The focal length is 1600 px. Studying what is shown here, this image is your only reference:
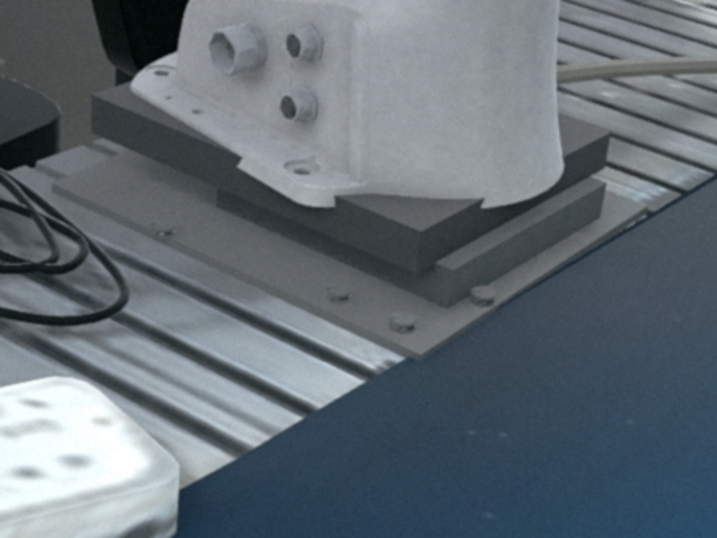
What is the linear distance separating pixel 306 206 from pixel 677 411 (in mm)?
192

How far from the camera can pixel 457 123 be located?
2.363 ft

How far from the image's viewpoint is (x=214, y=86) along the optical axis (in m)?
0.79

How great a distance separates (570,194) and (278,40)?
0.17 metres

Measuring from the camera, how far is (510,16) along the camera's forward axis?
27.97 inches

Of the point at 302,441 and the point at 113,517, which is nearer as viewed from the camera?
the point at 113,517

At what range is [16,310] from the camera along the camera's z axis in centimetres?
67.9

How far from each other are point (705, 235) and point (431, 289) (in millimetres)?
183

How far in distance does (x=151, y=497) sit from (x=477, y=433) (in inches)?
5.97

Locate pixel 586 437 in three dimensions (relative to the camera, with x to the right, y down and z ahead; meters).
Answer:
(0.092, 0.069, 0.647)

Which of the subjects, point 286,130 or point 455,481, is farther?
point 286,130

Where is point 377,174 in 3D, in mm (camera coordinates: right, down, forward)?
(8, -43, 723)

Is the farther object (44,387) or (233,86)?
(233,86)

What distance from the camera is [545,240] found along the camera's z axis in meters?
0.78

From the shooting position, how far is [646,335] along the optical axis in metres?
0.73

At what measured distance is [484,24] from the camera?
70.6 centimetres

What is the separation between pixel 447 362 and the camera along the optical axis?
2.262 feet

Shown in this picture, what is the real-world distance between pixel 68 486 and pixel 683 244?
1.281ft

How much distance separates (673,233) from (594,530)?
273 mm

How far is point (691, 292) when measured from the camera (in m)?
0.77

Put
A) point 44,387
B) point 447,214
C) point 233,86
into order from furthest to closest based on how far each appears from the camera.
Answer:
point 233,86
point 447,214
point 44,387

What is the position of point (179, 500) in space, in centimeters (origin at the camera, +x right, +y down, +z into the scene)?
(-6.5, 8.5, 58.4)

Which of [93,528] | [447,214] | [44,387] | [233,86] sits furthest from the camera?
[233,86]
